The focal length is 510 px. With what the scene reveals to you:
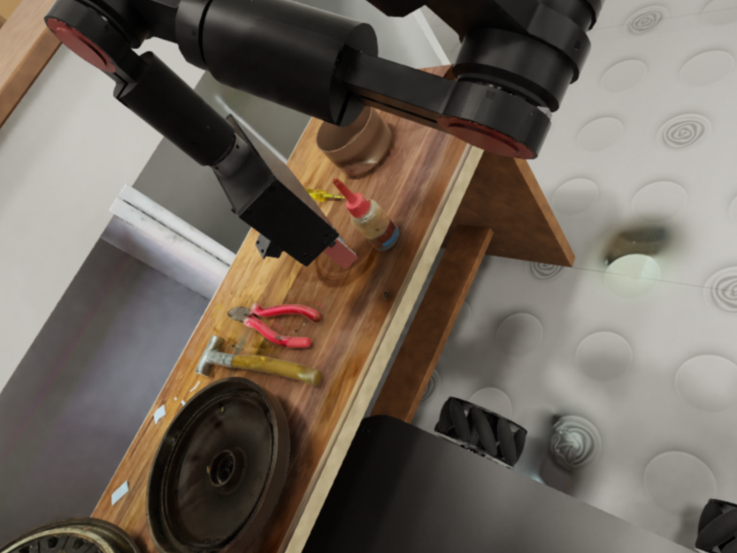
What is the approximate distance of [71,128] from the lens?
68.2 centimetres

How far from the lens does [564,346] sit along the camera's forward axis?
0.94m

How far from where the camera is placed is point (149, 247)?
90.3 centimetres

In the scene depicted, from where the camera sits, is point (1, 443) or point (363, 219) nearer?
point (363, 219)

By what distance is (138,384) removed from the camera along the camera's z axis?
3.798 feet

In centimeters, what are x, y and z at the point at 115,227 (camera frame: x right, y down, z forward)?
(-41.4, -7.9, 85.5)

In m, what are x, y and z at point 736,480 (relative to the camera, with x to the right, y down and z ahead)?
(0.527, 0.292, 0.709)

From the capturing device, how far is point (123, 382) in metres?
1.13

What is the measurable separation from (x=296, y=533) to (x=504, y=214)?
64.9cm

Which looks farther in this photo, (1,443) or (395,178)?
(1,443)

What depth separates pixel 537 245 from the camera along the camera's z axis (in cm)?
99.5

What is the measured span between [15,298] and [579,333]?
890 millimetres

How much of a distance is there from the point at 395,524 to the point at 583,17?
22.89 inches

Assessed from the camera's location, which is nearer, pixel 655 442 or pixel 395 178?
pixel 395 178

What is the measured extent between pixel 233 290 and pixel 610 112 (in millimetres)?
908

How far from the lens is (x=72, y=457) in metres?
1.08

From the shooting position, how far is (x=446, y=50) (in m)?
1.60
